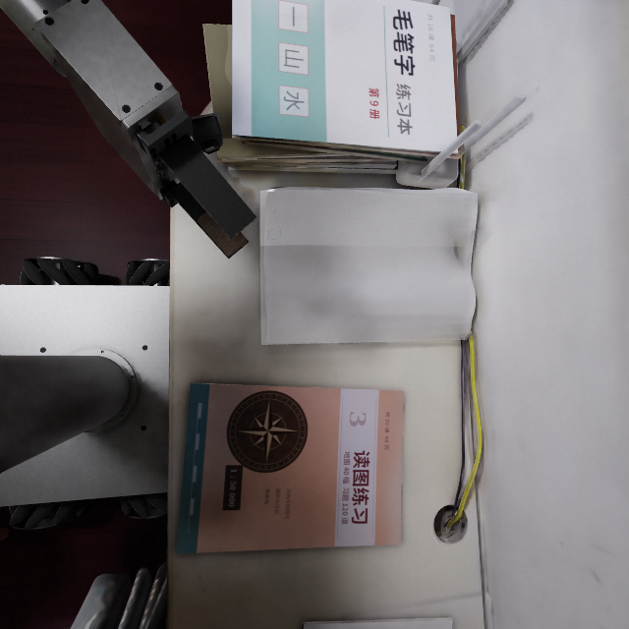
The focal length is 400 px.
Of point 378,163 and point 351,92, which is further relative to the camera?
point 378,163

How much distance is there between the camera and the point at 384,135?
1.684 feet

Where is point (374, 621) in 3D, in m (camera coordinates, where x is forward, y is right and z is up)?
(0.534, 0.081, -0.413)

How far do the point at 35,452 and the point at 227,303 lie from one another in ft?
1.099

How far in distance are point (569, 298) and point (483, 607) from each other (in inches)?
18.12

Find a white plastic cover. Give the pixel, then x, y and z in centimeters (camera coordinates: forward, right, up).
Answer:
(395, 285), at (57.5, 11.7, 4.2)

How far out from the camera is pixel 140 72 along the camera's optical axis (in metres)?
0.263

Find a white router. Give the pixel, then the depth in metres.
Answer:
[429, 174], 0.578 metres

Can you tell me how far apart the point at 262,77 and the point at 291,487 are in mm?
526

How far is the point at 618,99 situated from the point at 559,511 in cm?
43.1

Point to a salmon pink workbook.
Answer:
(268, 463)

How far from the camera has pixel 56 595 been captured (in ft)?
3.634

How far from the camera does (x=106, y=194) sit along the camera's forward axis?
4.080 ft

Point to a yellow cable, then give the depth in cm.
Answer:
(478, 420), 57.7 cm

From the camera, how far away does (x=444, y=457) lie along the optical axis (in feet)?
1.909

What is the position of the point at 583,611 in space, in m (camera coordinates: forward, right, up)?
(0.419, 0.284, -0.314)

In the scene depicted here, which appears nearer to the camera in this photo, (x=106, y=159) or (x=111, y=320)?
(x=111, y=320)

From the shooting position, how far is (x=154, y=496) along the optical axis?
101.2 centimetres

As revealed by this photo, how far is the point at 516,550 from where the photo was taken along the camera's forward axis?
519 millimetres

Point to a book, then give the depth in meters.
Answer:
[352,157], 0.566 meters

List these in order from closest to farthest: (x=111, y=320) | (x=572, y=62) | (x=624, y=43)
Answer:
(x=624, y=43)
(x=572, y=62)
(x=111, y=320)

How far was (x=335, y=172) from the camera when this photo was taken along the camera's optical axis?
0.596 meters
